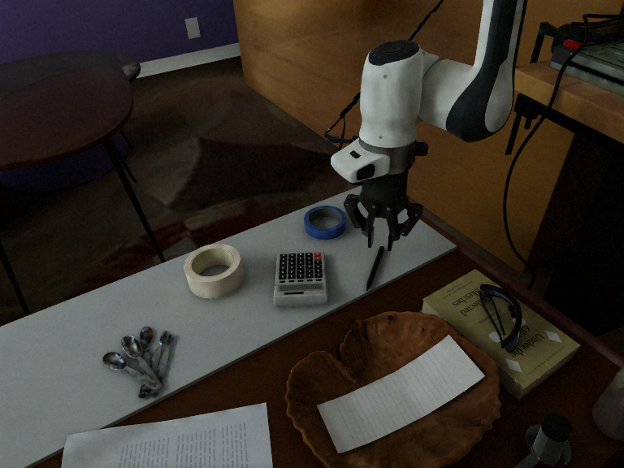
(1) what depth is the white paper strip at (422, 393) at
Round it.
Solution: Approximately 63 cm.
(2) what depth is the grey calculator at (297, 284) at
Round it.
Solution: Approximately 80 cm.
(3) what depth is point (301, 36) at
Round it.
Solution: Approximately 211 cm.
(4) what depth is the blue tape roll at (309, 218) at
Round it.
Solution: Approximately 95 cm.
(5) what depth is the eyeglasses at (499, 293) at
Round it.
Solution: Approximately 73 cm.
